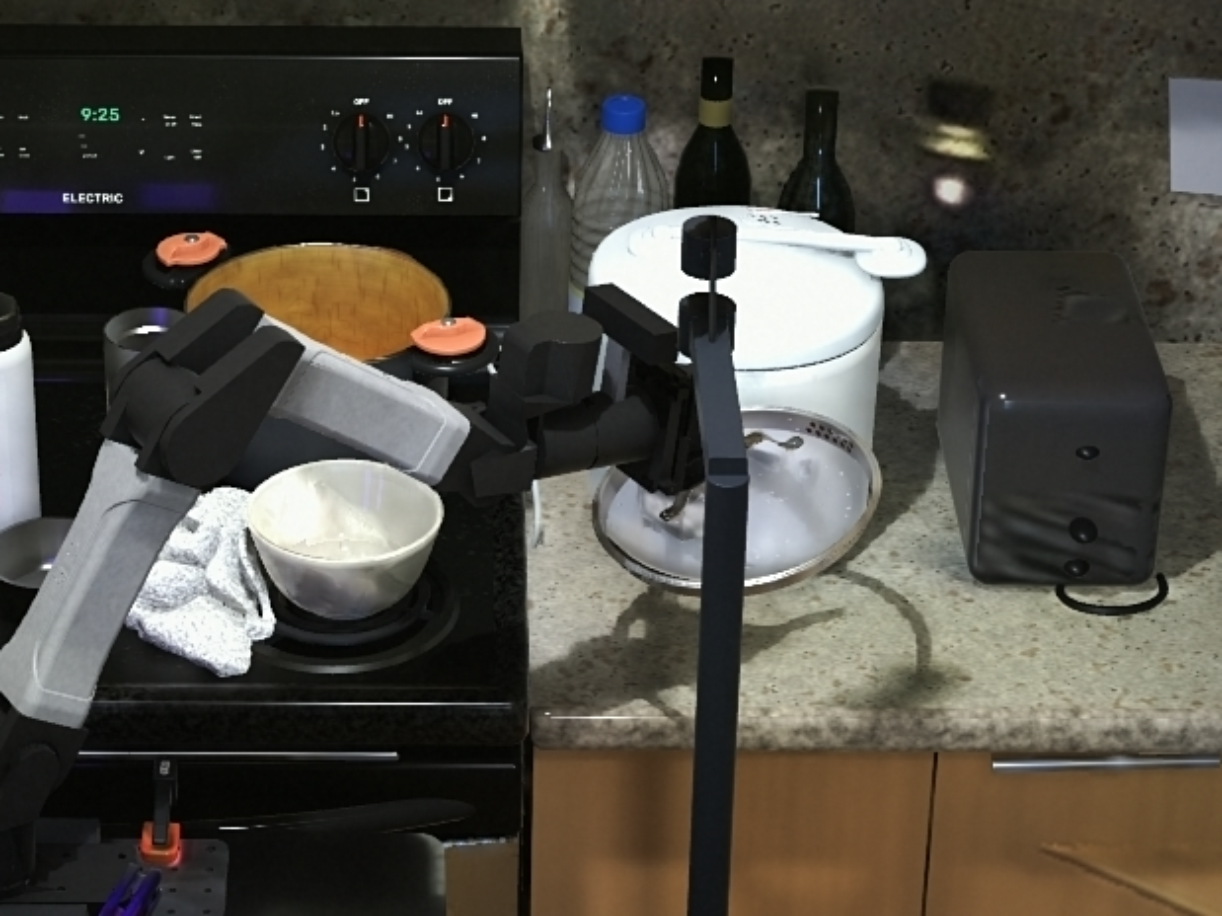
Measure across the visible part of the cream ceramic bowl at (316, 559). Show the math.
Physical size ≈ 15.3 cm
Opposite edges: (255, 491), (420, 573)
Size in pixels = √((420 − 255)² + (573 − 491)²) = 184 px
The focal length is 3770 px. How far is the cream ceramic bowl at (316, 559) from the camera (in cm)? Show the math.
Distance = focal length × physical size ÷ size in pixels = 3770 × 15.3 ÷ 184 = 313.5 cm
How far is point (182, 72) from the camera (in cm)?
327.8
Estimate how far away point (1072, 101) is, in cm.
341.6
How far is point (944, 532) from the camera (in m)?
3.233
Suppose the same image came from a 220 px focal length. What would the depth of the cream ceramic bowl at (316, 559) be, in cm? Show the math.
Distance = focal length × physical size ÷ size in pixels = 220 × 15.3 ÷ 184 = 18.3 cm
